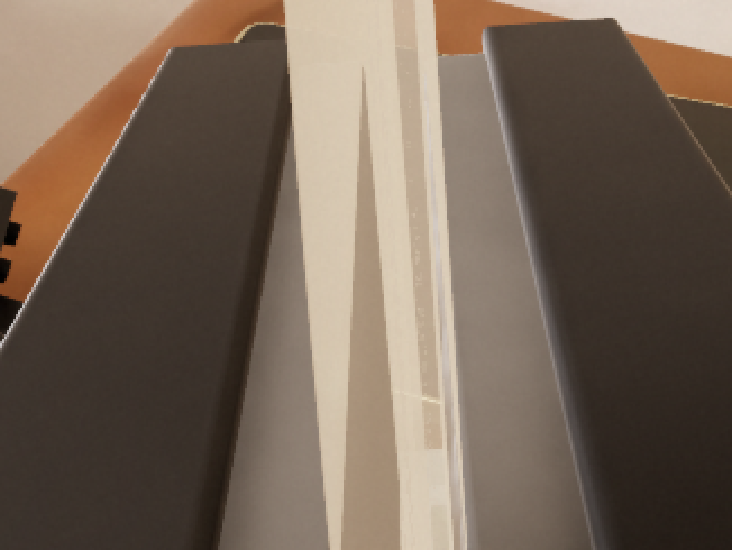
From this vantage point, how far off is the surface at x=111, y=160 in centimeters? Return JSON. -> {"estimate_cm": 4.9}
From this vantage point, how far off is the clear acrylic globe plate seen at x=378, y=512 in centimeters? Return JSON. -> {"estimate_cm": 2.7}
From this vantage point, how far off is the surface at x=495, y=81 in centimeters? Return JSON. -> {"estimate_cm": 5.4}
